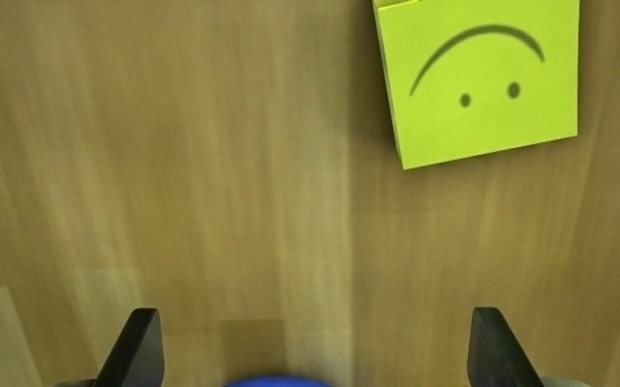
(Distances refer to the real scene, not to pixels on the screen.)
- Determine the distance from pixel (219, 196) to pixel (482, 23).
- 10.1 cm.
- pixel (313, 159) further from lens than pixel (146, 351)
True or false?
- True.
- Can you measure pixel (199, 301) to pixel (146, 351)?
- 8.5 cm.
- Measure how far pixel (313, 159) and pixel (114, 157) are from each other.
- 6.6 cm.
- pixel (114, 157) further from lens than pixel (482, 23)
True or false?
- True.
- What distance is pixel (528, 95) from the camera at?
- 16.5 cm.
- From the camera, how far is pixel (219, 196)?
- 20.0 cm.
